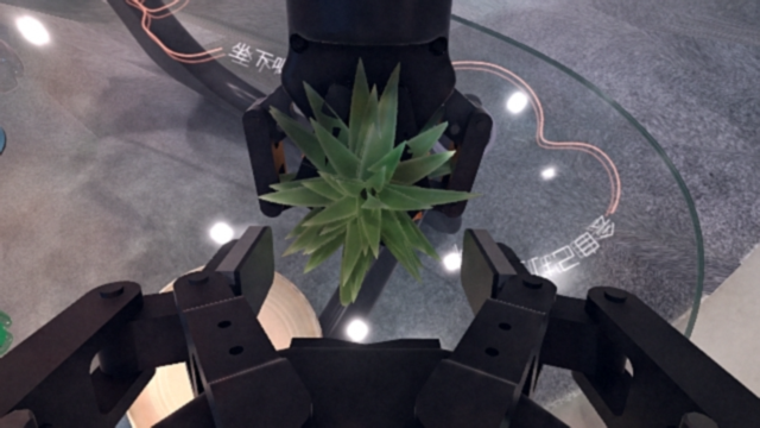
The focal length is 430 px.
Question: For alignment with point (349, 87), what lateral step should the arm take?
Answer: In the left-right direction, point (349, 87) is displaced from the claw by 0.9 cm to the left.

Question: For alignment with point (356, 25), what lateral step should the arm take?
Answer: In the left-right direction, point (356, 25) is displaced from the claw by 0.4 cm to the left.

Question: What planar move lines the claw up with point (366, 262), no forward motion?
Answer: Lining the jaws up with point (366, 262) requires a translation of 0.1 cm to the left and 2.3 cm down.

Question: Self-check: in my camera frame, up or down to aim at point (349, 87)?
Answer: In the gripper's camera frame, the direction toward point (349, 87) is up.

Question: depth from camera for point (366, 262)
Answer: The range from the camera to point (366, 262) is 19.9 cm.

Question: Quick check: fingertips to point (356, 25), along the approach axis, how far?
Answer: Counting only the direction the gripper points, point (356, 25) is ahead of the jaw tips by 4.0 cm.

